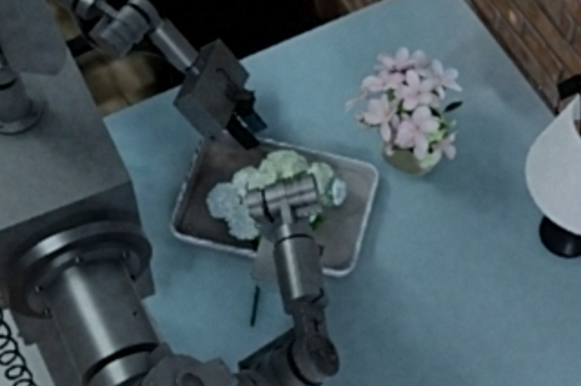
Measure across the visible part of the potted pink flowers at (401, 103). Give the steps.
Real size ≈ 18.2 cm
Opposite edges: (365, 79), (453, 138)
Size in the image = √((453 − 365)² + (138 − 79)²) = 106 px
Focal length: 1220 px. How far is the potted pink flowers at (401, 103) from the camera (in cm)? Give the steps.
Depth = focal length × real size / size in the image = 1220 × 18.2 / 106 = 209.5 cm
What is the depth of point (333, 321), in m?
1.981
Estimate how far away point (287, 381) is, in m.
1.572
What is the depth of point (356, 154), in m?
2.145
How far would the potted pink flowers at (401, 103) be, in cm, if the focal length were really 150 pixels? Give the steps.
Depth = focal length × real size / size in the image = 150 × 18.2 / 106 = 25.8 cm
